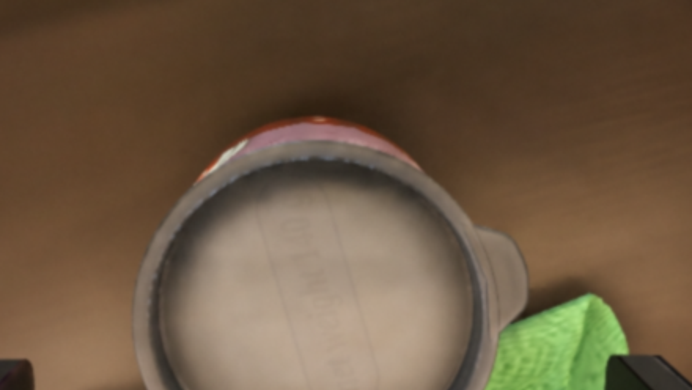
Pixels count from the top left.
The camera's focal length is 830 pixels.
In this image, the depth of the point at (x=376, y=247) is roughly 6.0 inches.
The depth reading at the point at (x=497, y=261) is 5.8 inches.
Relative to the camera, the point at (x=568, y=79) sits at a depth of 7.8 inches.
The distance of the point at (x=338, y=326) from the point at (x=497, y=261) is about 1.2 inches.
